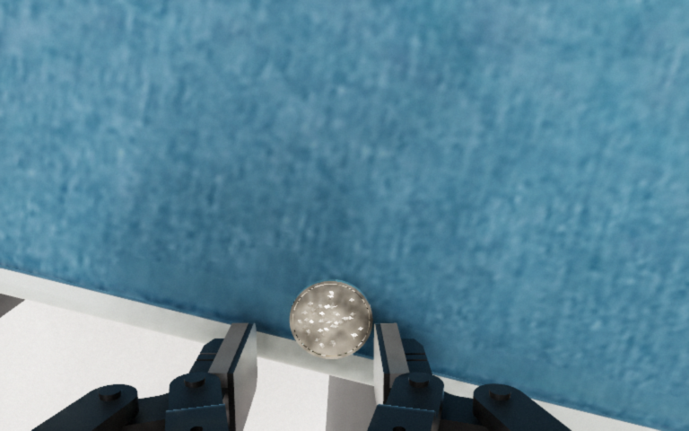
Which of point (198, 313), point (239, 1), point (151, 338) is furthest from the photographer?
point (151, 338)

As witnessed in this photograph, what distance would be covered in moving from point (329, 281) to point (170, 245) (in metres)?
0.050

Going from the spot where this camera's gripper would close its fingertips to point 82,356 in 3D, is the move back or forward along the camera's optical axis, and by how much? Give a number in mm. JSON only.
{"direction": "forward", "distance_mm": 822}

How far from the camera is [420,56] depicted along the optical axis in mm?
185

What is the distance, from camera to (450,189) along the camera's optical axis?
0.635ft

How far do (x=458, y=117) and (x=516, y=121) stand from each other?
17 millimetres

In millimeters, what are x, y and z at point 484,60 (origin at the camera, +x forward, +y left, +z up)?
(185, -40, 44)

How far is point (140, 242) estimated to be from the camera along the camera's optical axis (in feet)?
0.649

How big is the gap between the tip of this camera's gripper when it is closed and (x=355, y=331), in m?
0.016

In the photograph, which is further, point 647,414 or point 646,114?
point 647,414

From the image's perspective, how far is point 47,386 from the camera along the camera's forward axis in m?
1.029

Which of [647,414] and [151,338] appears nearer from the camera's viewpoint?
[647,414]

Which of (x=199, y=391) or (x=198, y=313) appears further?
(x=198, y=313)

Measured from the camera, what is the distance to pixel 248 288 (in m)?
0.201

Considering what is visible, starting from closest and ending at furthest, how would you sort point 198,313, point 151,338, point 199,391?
point 199,391 < point 198,313 < point 151,338

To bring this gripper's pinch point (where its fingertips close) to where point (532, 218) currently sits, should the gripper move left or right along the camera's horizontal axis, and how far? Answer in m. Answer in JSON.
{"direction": "right", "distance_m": 0.066}

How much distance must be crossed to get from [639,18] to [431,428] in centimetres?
13.0

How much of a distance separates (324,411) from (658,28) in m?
0.936

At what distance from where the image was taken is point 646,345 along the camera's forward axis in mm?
204

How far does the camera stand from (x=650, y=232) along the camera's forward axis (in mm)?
196

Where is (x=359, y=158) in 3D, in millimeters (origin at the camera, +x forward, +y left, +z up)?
(192, -4, 17)

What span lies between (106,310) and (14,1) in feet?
0.314

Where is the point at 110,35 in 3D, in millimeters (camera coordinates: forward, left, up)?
(184, 67, 51)

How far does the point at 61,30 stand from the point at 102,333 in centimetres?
90.7

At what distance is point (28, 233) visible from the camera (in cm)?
19.8

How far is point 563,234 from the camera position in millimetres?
196

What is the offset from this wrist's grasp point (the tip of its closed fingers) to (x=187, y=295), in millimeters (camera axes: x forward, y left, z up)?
(6, 40, 19)
